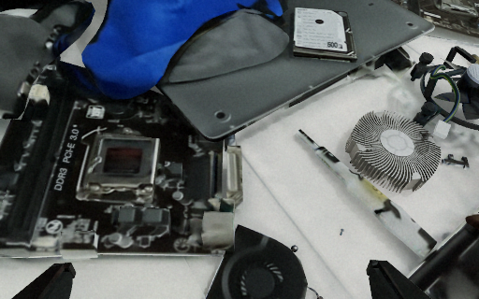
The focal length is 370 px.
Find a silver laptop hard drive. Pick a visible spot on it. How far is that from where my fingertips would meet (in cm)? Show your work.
Where the fingertips would meet: at (225, 264), depth: about 10.5 cm
Silver laptop hard drive: at (309, 36), depth: about 40.7 cm
Ahead = object depth - fingertip depth = 40.7 - 10.5 = 30.2 cm
Right of the fingertips: about 8.1 cm
Down from the fingertips: about -15.7 cm
Total distance = sqrt(ahead^2 + right^2 + down^2) = sqrt(30.2^2 + 8.1^2 + (-15.7)^2) = 35.0 cm
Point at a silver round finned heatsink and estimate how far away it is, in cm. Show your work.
Position in the image: (413, 143)
Opposite edges: (352, 129), (433, 173)
Apparent span = sqrt((433 - 352)^2 + (173 - 129)^2) = 92 px
Physical span: about 8.3 cm
Distance = focal length * physical span / apparent span = 370 * 8.3 / 92 = 33.4 cm
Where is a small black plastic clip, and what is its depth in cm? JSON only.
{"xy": [450, 160], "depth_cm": 37.2}
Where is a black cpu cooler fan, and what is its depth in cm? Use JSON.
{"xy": [468, 94], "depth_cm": 36.7}
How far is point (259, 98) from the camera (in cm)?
35.0
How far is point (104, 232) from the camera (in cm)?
27.6
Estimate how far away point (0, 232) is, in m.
0.254
